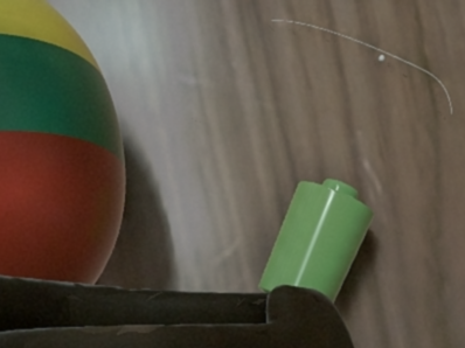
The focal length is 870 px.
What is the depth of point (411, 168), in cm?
19.4
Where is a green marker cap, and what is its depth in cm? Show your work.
Pixel: (340, 228)
Edge pixels: (280, 228), (354, 257)
Span in the image = √((354 - 280)² + (257 - 228)²) = 79 px
Real span ≈ 1.7 cm
Depth = focal length · real span / span in the image = 870 · 1.7 / 79 = 18.7 cm
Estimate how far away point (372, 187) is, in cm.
19.3
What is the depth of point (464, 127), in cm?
19.5
